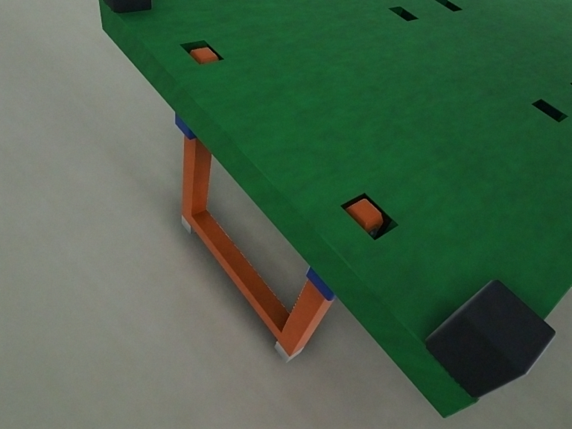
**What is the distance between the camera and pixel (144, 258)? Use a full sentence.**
The picture puts pixel (144, 258) at a depth of 13 cm.

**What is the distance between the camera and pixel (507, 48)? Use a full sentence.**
The picture puts pixel (507, 48) at a depth of 14 cm.

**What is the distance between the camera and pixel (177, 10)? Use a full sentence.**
The picture puts pixel (177, 10) at a depth of 10 cm.

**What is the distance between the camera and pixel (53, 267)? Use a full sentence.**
The picture puts pixel (53, 267) at a depth of 12 cm.

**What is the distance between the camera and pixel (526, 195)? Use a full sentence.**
The picture puts pixel (526, 195) at a depth of 9 cm.

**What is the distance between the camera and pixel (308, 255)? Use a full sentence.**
The picture puts pixel (308, 255) at a depth of 7 cm.

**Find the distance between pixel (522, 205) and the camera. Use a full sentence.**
From the viewpoint of this photo, pixel (522, 205) is 8 cm away.

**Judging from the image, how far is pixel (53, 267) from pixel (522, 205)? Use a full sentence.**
Pixel (53, 267) and pixel (522, 205) sit about 13 cm from each other.

